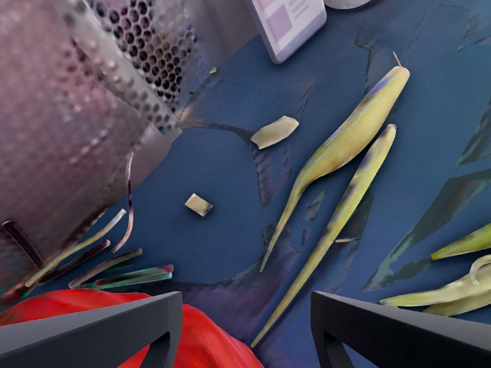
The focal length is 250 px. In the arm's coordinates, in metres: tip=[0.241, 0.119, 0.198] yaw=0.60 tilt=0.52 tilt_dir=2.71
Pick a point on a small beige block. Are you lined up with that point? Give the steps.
Small beige block: pixel (193, 204)
Where the gripper would land: (287, 295)
Error right in the picture ≈ -0.085 m
Error up in the picture ≈ 0.079 m
Picture right, in the arm's axes = (cos(yaw), sin(yaw)) = (cos(0.60), sin(0.60)) = (0.825, 0.565)
Picture up, in the arm's axes = (-sin(yaw), cos(yaw)) = (-0.565, 0.825)
Move = error right · picture right + error up · picture up = -0.085 · (0.825, 0.565) + 0.079 · (-0.565, 0.825) = (-0.115, 0.017) m
Target = tip + move = (0.241, 0.119) + (-0.115, 0.017) = (0.126, 0.136) m
Length of the move = √((-0.115)² + 0.017²) = 0.116 m
Lined up (within 0.02 m)? 0.116 ≥ 0.02, so no
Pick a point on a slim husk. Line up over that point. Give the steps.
Slim husk: pixel (368, 175)
Where the gripper would land: (287, 295)
Error right in the picture ≈ 0.072 m
Error up in the picture ≈ 0.089 m
Picture right, in the arm's axes = (cos(yaw), sin(yaw)) = (cos(0.60), sin(0.60)) = (0.825, 0.565)
Picture up, in the arm's axes = (-sin(yaw), cos(yaw)) = (-0.565, 0.825)
Move = error right · picture right + error up · picture up = 0.072 · (0.825, 0.565) + 0.089 · (-0.565, 0.825) = (0.009, 0.114) m
Target = tip + move = (0.241, 0.119) + (0.009, 0.114) = (0.250, 0.233) m
Length of the move = √(0.009² + 0.114²) = 0.114 m
Lined up to begin with (within 0.02 m)? 0.114 ≥ 0.02, so no
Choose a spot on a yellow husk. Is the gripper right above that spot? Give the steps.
Yellow husk: pixel (336, 156)
Where the gripper would land: (287, 295)
Error right in the picture ≈ 0.049 m
Error up in the picture ≈ 0.107 m
Picture right, in the arm's axes = (cos(yaw), sin(yaw)) = (cos(0.60), sin(0.60)) = (0.825, 0.565)
Picture up, in the arm's axes = (-sin(yaw), cos(yaw)) = (-0.565, 0.825)
Move = error right · picture right + error up · picture up = 0.049 · (0.825, 0.565) + 0.107 · (-0.565, 0.825) = (-0.020, 0.116) m
Target = tip + move = (0.241, 0.119) + (-0.020, 0.116) = (0.221, 0.235) m
Length of the move = √((-0.020)² + 0.116²) = 0.118 m
Lined up (within 0.02 m)? 0.118 ≥ 0.02, so no
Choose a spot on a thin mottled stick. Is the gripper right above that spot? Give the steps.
Thin mottled stick: pixel (126, 276)
Where the gripper would land: (287, 295)
Error right in the picture ≈ -0.144 m
Error up in the picture ≈ 0.014 m
Picture right, in the arm's axes = (cos(yaw), sin(yaw)) = (cos(0.60), sin(0.60)) = (0.825, 0.565)
Picture up, in the arm's axes = (-sin(yaw), cos(yaw)) = (-0.565, 0.825)
Move = error right · picture right + error up · picture up = -0.144 · (0.825, 0.565) + 0.014 · (-0.565, 0.825) = (-0.127, -0.070) m
Target = tip + move = (0.241, 0.119) + (-0.127, -0.070) = (0.114, 0.049) m
Length of the move = √((-0.127)² + (-0.070)²) = 0.145 m
Lined up (within 0.02 m)? 0.145 ≥ 0.02, so no
